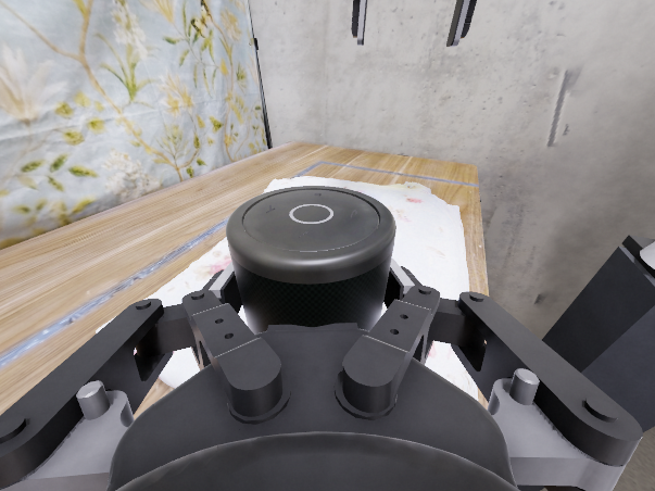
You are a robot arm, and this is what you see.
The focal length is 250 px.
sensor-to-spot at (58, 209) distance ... 45.4 cm
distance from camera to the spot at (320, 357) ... 7.2 cm
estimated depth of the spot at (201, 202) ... 57.7 cm
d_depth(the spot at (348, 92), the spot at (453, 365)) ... 73.3 cm
